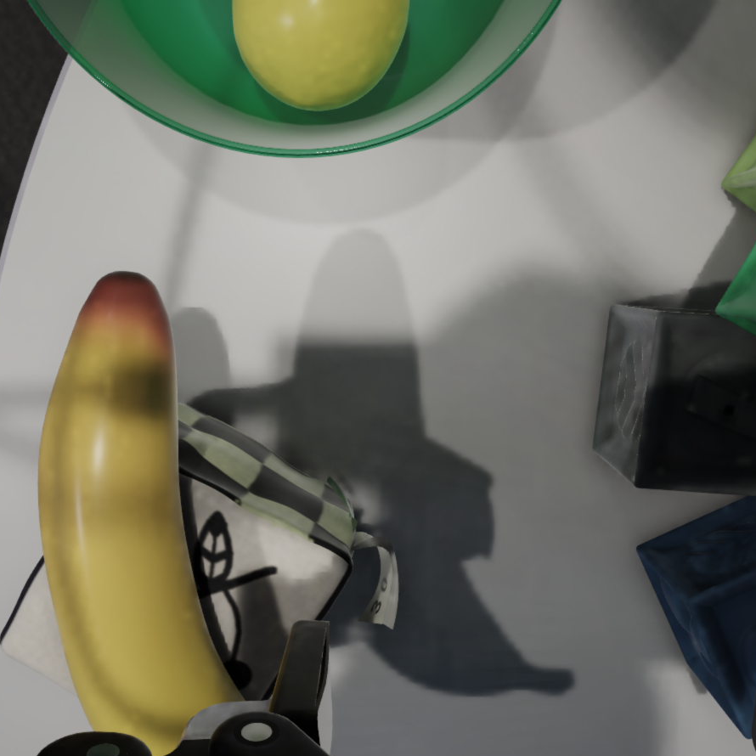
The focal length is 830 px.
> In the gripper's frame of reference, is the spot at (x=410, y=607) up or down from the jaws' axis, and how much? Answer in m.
Down by 0.053 m.
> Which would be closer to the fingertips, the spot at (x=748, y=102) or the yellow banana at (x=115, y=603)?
The yellow banana at (x=115, y=603).
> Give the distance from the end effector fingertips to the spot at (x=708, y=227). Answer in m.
0.195 m.
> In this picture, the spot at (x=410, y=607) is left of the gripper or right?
Left.
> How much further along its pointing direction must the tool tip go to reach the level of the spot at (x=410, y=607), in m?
0.148 m.
